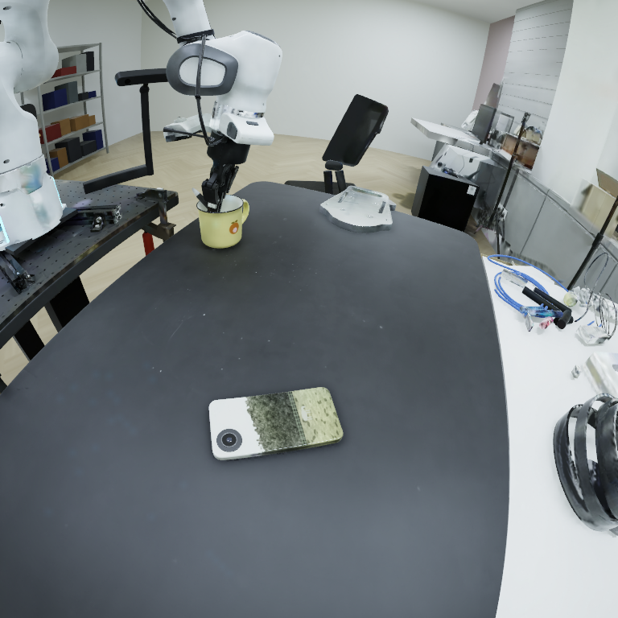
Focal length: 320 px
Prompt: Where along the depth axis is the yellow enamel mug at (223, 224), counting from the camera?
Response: The yellow enamel mug at (223, 224) sits about 23 in away.

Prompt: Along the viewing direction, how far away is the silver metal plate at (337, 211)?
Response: About 30 in from the camera.

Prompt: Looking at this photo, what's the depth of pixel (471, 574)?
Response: I'd estimate 9 in.

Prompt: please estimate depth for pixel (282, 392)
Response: 15 in or so.

